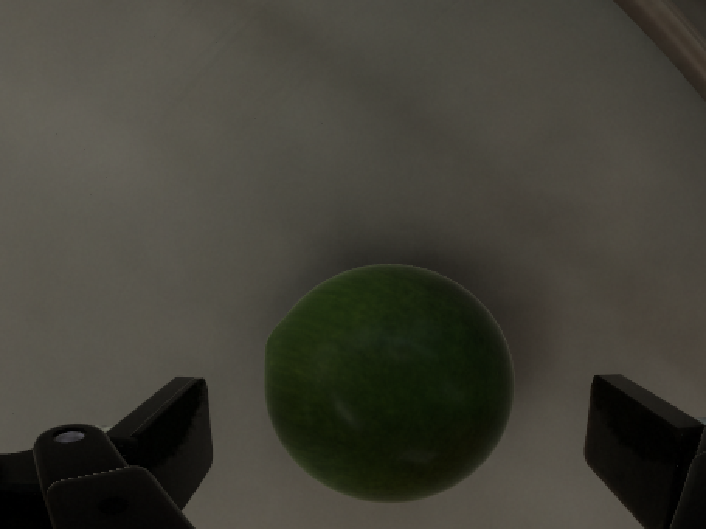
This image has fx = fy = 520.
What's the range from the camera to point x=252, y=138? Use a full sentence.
The z-distance from the camera to point x=252, y=138 is 14 centimetres.
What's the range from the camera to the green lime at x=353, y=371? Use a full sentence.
The z-distance from the camera to the green lime at x=353, y=371 is 10 centimetres.
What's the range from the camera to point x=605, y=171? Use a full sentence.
The z-distance from the camera to point x=605, y=171 is 14 centimetres.
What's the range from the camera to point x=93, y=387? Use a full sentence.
The z-distance from the camera to point x=93, y=387 is 16 centimetres.
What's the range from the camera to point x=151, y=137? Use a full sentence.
The z-distance from the camera to point x=151, y=137 is 14 centimetres.
